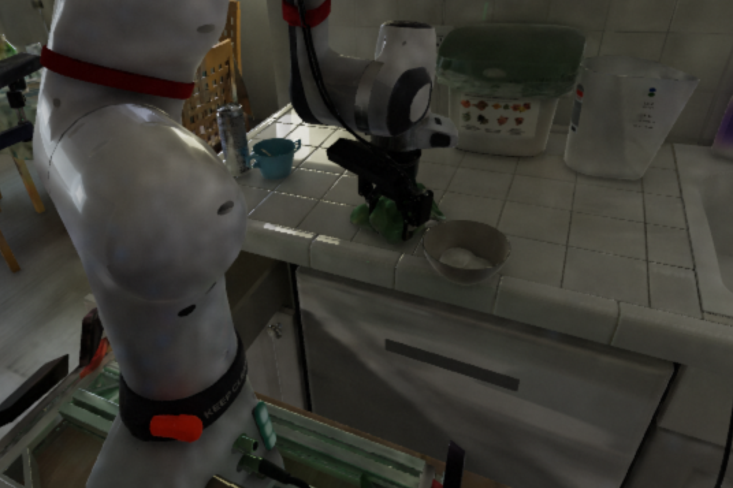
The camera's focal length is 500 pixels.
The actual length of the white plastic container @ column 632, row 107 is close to 23.1 centimetres.
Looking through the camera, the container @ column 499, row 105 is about 104.3 centimetres away.
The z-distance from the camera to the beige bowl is 78.7 centimetres.
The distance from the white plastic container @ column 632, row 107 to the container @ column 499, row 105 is 23.2 centimetres.
